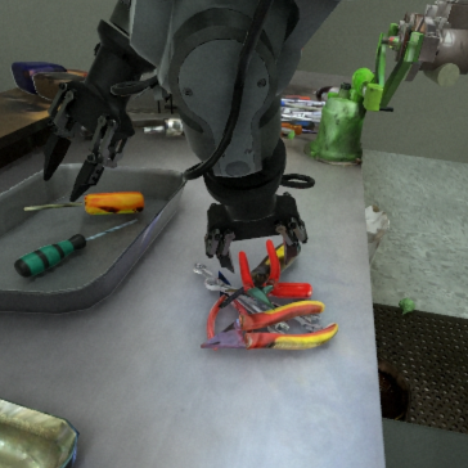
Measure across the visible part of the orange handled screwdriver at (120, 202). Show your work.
Real span ≈ 8.8 cm
Edges: (85, 204), (143, 201)
Apparent span = √((143 − 85)² + (204 − 201)²) = 58 px
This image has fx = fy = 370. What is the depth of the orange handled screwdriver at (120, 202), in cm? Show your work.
Distance from the camera = focal length × real span ÷ apparent span = 370 × 8.8 ÷ 58 = 56.1 cm
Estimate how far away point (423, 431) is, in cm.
102.5
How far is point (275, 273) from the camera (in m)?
0.45
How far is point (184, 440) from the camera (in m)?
0.33
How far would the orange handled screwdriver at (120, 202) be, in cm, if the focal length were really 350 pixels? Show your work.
Distance from the camera = focal length × real span ÷ apparent span = 350 × 8.8 ÷ 58 = 53.1 cm
